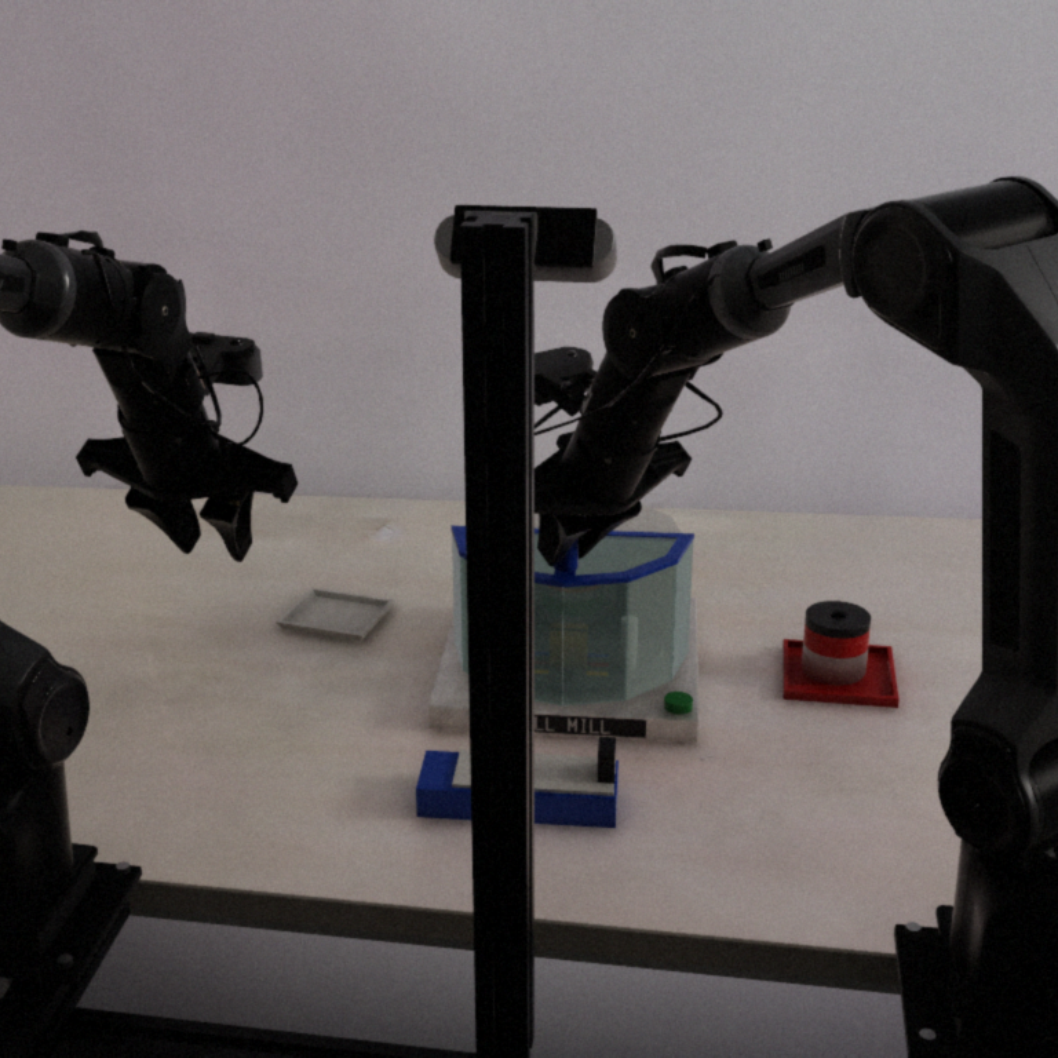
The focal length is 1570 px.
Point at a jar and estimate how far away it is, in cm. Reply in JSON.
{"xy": [846, 657], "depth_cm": 126.7}
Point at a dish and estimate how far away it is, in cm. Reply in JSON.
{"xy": [339, 617], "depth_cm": 141.1}
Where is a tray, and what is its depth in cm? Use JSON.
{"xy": [869, 689], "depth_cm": 127.2}
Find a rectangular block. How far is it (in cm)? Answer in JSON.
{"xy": [580, 798], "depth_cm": 110.2}
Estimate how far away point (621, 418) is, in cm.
105.4
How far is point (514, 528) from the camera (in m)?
0.77
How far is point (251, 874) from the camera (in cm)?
107.2
